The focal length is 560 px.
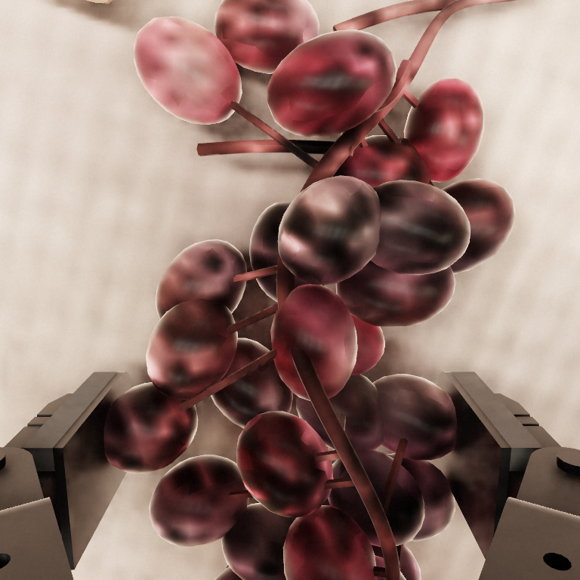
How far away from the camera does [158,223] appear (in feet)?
0.416

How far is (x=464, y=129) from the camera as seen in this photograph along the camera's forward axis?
0.333ft

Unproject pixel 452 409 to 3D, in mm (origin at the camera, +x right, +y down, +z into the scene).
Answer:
(32, 24, 111)

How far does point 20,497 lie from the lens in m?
0.073

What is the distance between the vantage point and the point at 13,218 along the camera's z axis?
127mm

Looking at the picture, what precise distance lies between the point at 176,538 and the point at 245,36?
0.096m

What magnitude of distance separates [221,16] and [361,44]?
30mm

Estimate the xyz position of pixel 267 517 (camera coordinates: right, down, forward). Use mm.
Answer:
(-4, 45, 111)

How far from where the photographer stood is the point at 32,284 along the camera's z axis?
0.131 metres

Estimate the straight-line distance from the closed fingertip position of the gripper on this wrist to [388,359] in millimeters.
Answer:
28

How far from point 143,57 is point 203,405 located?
0.262ft

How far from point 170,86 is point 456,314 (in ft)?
0.262

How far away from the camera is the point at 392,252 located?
3.55 inches

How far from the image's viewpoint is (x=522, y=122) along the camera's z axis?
0.392 feet

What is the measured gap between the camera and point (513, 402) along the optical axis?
0.114 m

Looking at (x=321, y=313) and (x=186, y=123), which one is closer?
(x=321, y=313)

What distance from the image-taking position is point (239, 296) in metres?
0.111

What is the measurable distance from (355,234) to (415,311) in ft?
0.079

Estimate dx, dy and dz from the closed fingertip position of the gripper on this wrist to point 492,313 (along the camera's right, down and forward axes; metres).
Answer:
(0.048, -0.022, 0.004)

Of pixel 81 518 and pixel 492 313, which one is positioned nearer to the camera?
pixel 81 518

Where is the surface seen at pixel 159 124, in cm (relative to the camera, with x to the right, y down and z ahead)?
(-2.8, -3.6, 12.1)

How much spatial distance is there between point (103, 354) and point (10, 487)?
2.43 inches

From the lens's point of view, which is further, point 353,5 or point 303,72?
point 353,5

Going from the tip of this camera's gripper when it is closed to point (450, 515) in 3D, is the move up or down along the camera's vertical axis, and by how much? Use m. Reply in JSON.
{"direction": "down", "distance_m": 0.018}

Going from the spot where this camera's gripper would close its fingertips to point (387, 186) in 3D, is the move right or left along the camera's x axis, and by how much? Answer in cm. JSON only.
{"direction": "right", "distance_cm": 1.7}
